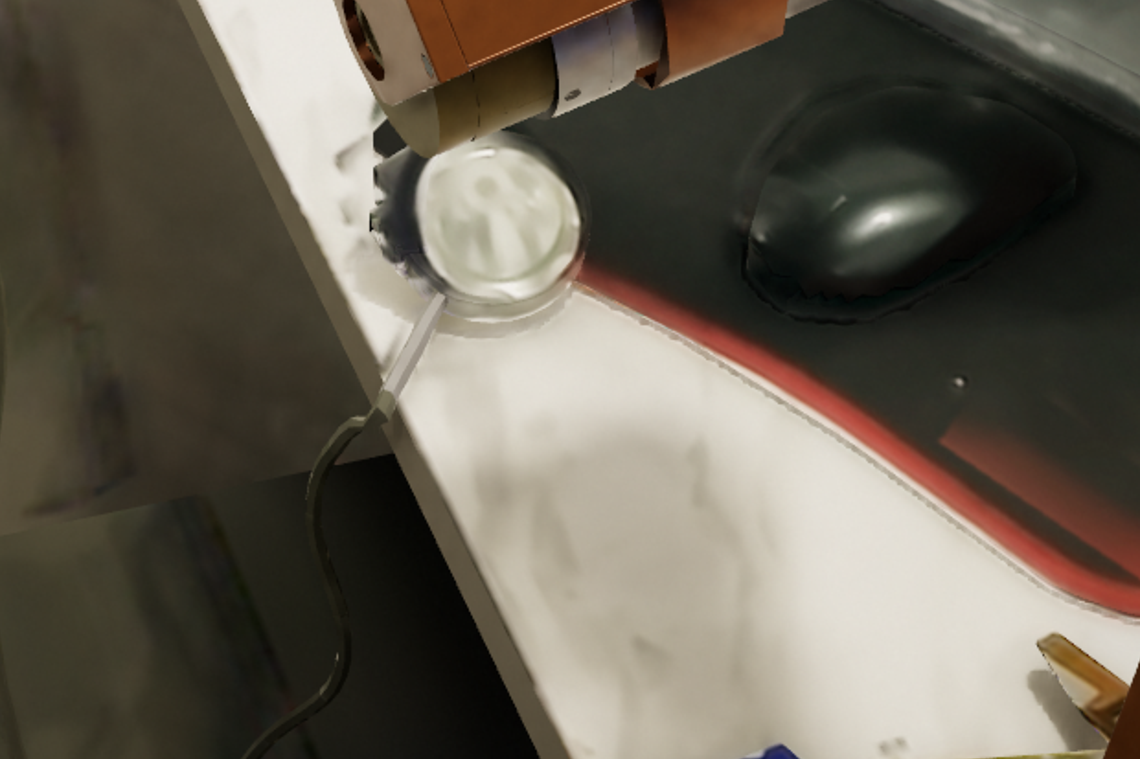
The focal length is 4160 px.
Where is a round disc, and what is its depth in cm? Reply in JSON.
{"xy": [519, 239], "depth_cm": 108.9}
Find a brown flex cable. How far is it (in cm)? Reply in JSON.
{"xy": [1085, 690], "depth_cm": 97.7}
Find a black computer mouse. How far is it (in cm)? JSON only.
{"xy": [914, 151], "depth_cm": 112.5}
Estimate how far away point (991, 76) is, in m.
1.186
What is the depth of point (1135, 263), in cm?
112.0
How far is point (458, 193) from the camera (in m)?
1.095
